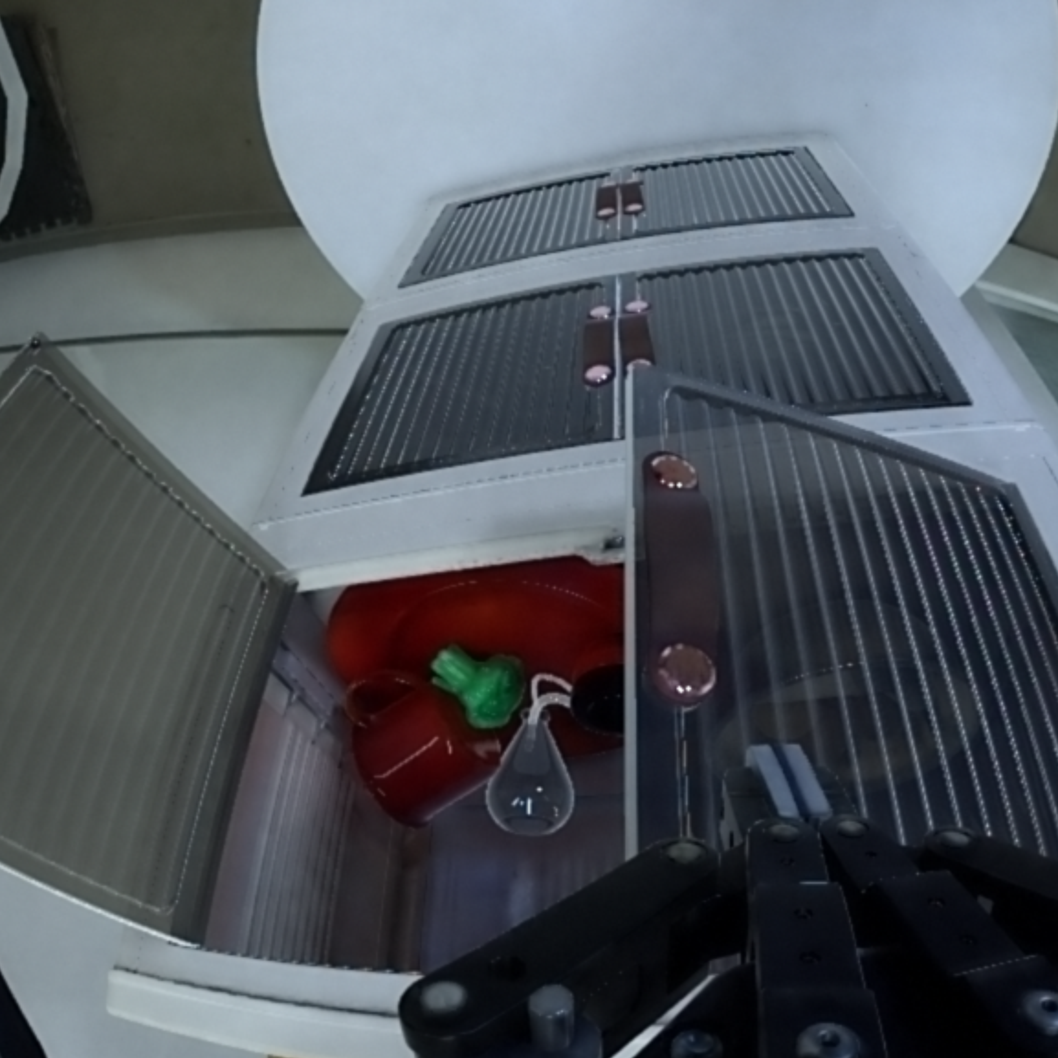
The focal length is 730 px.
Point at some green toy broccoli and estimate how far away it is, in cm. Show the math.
Location: (484, 683)
Edges: (433, 679), (522, 697)
Apparent span = sqrt((522 - 433)^2 + (697 - 679)^2) = 91 px
True span: about 6.0 cm
Depth = focal length * true span / apparent span = 730 * 6.0 / 91 = 48.1 cm
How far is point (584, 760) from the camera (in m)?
0.576
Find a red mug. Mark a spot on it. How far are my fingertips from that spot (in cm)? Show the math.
Where the fingertips would meet: pixel (765, 787), depth: about 16.5 cm
Red mug: pixel (415, 752), depth: about 43.7 cm
Ahead = object depth - fingertip depth = 43.7 - 16.5 = 27.2 cm
Right of the fingertips: about -17.1 cm
Down from the fingertips: about 4.7 cm
Distance = sqrt(ahead^2 + right^2 + down^2) = sqrt(27.2^2 + (-17.1)^2 + 4.7^2) = 32.5 cm
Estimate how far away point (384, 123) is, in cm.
63.7
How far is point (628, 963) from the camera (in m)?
0.094
